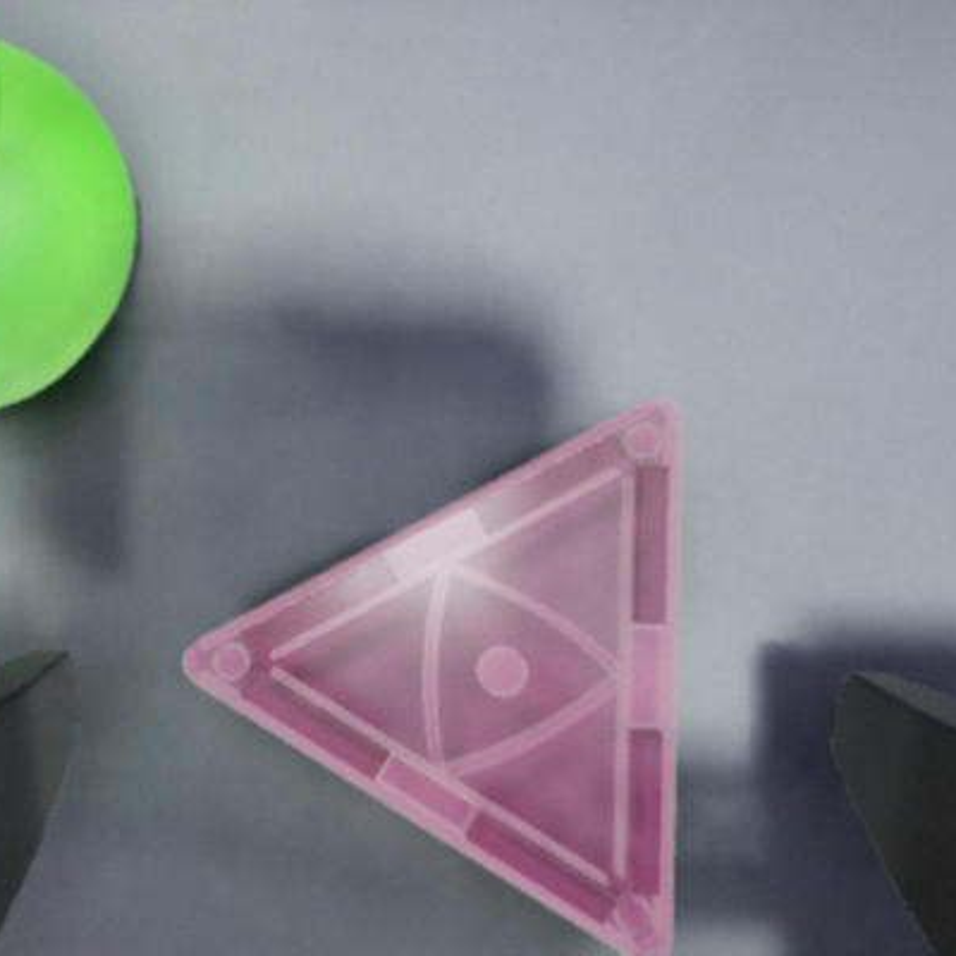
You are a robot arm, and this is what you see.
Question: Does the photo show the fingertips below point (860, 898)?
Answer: No

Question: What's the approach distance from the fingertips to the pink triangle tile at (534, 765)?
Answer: 1.0 cm

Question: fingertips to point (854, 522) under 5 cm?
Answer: No

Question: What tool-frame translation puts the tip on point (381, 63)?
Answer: Left 0.9 cm, then up 7.3 cm, then forward 4.3 cm

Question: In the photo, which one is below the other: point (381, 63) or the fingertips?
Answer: The fingertips

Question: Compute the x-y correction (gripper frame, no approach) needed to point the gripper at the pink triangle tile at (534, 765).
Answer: Right 1.1 cm, then down 1.4 cm

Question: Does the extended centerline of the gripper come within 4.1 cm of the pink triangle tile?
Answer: Yes

